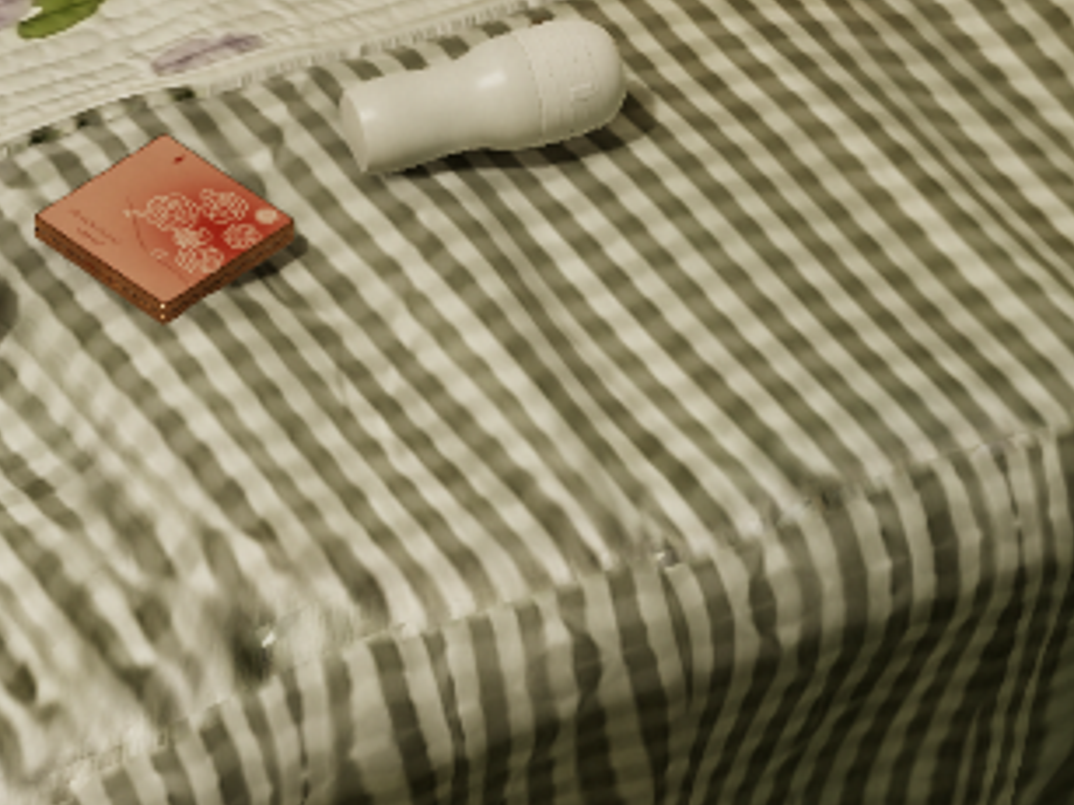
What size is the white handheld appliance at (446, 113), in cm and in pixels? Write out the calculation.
Actual span ~ 10.7 cm
Edges: (350, 146), (618, 56)
Span in the image = sqrt((618 - 350)**2 + (146 - 56)**2) = 283 px
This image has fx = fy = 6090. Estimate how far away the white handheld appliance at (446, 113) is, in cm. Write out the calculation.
Distance = focal length * actual span / span in the image = 6090 * 10.7 / 283 = 230.3 cm
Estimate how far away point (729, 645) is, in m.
2.17
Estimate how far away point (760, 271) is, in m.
2.26
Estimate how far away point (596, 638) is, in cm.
215.0
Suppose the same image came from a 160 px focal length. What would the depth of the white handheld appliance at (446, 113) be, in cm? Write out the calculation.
Distance = focal length * actual span / span in the image = 160 * 10.7 / 283 = 6.0 cm
